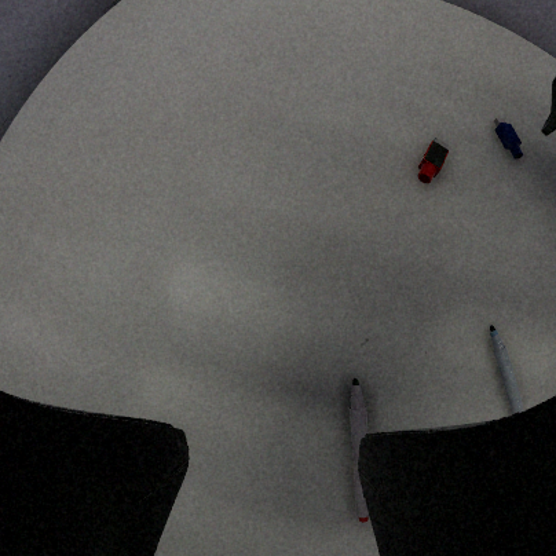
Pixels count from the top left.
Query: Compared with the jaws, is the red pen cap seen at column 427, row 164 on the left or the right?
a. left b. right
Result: b. right
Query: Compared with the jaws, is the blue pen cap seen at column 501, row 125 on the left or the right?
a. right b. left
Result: a. right
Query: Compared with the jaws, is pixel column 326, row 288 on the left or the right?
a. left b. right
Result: b. right
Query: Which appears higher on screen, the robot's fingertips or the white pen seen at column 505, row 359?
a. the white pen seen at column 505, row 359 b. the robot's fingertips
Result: a. the white pen seen at column 505, row 359
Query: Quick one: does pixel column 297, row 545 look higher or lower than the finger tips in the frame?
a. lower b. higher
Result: a. lower
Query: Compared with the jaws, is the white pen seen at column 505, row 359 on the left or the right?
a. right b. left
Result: a. right
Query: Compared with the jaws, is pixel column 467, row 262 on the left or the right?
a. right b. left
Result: a. right
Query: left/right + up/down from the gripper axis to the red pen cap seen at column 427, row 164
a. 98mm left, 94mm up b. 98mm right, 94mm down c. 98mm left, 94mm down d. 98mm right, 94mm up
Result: d. 98mm right, 94mm up
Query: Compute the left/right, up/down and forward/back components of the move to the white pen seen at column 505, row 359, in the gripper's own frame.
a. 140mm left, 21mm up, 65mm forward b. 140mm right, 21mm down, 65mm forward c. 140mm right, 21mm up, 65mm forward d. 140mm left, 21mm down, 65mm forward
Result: b. 140mm right, 21mm down, 65mm forward
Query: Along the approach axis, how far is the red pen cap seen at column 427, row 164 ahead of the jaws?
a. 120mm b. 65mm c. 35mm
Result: a. 120mm
